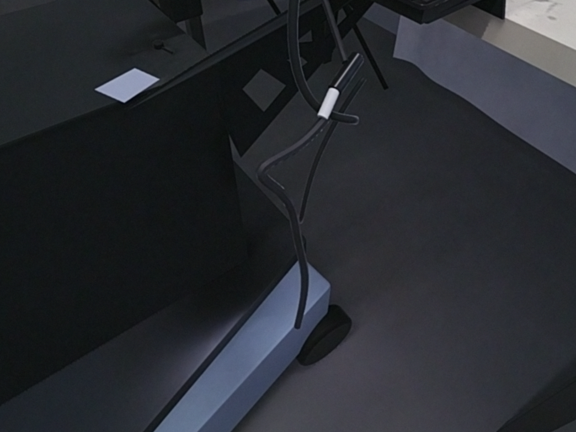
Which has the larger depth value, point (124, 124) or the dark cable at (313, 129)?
point (124, 124)

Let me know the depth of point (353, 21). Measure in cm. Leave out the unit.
42.8

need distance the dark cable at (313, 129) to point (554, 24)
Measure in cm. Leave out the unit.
22.4

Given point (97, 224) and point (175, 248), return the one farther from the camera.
point (175, 248)

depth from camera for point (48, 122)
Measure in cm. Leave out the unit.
39.1

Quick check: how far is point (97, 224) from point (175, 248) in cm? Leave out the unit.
13.6

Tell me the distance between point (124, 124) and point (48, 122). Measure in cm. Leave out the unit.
7.0

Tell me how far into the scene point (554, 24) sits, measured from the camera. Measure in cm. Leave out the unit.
32.4

